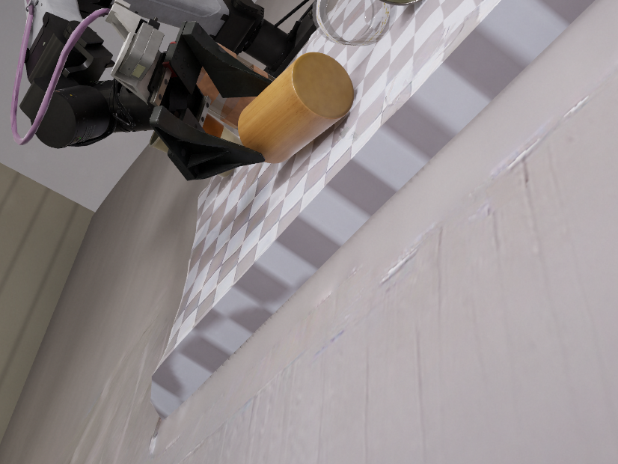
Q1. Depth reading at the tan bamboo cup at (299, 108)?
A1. 31.6 inches

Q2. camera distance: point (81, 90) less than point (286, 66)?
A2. yes

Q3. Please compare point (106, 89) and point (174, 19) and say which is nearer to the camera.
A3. point (106, 89)

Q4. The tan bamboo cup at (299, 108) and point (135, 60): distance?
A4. 6.4 inches

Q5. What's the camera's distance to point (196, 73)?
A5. 35.5 inches

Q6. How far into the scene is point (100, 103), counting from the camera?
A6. 34.3 inches

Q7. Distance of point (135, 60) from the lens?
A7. 31.5 inches

